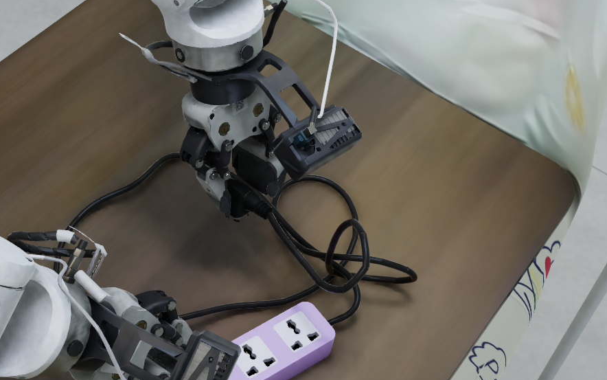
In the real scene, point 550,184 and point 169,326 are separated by 20.6in, point to point.
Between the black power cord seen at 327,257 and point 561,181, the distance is 13.2in.
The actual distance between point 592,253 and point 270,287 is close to 47.6in.
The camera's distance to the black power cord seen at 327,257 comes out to 40.0in.
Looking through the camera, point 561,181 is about 47.7in away.
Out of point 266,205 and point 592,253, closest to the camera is point 266,205.
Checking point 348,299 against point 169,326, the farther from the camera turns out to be point 348,299.
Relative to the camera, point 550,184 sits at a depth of 47.5in.
